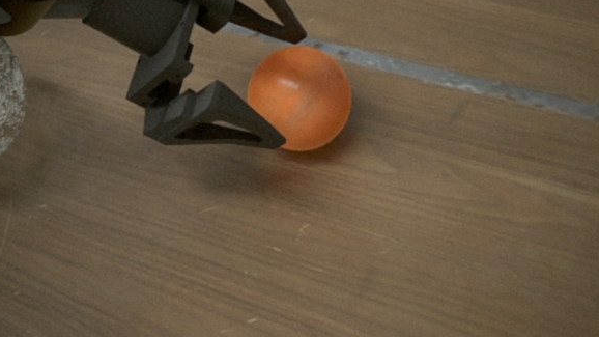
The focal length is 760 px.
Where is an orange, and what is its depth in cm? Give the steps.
Location: (301, 111)
Edge pixels: (270, 54), (333, 137)
Size in pixels = √((333 − 270)² + (137 − 54)²) = 104 px
True size ≈ 7.4 cm
Depth = focal length × true size / size in pixels = 760 × 7.4 / 104 = 54.1 cm
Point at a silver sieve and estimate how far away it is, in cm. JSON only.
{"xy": [1, 44], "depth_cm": 56.3}
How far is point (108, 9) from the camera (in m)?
0.450
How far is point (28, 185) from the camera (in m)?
0.582
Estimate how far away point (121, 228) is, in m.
0.539
